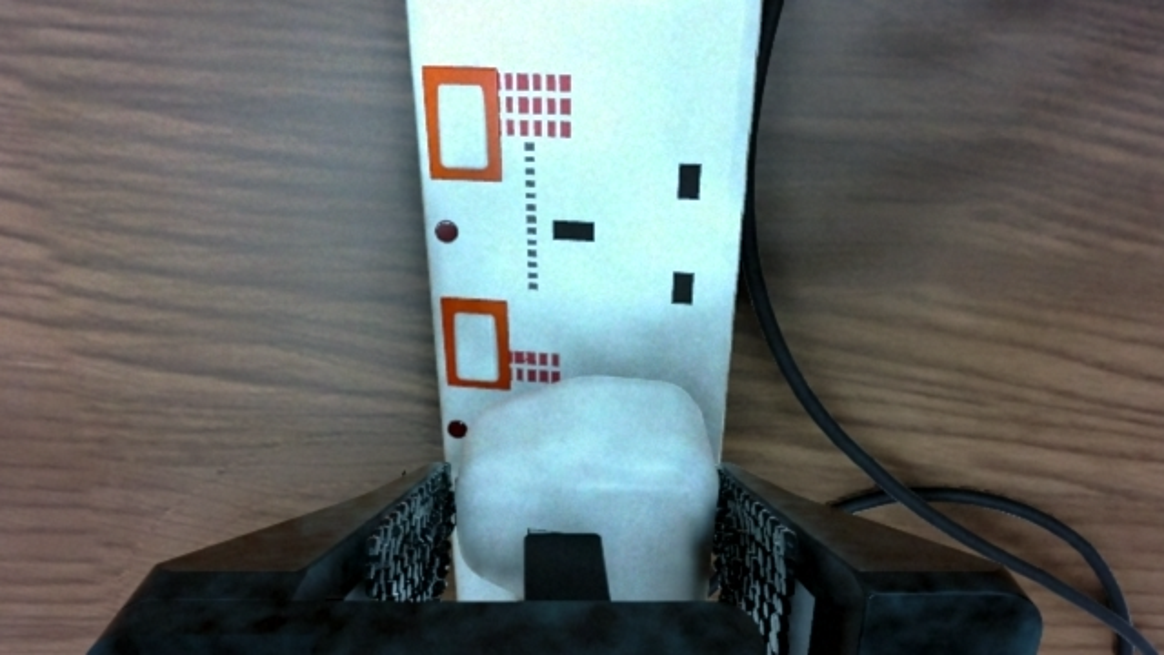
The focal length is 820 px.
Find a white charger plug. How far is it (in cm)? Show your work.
Pixel: (648, 455)
Edges: (454, 488), (718, 488)
Size in pixels = 718 − 454 = 264 px
Physical size ≈ 4.9 cm
Depth = focal length × physical size / size in pixels = 820 × 4.9 / 264 = 15.2 cm
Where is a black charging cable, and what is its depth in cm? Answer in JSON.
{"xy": [1030, 513], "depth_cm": 22.4}
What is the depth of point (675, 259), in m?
0.161
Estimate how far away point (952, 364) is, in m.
0.208
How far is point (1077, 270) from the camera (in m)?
0.197
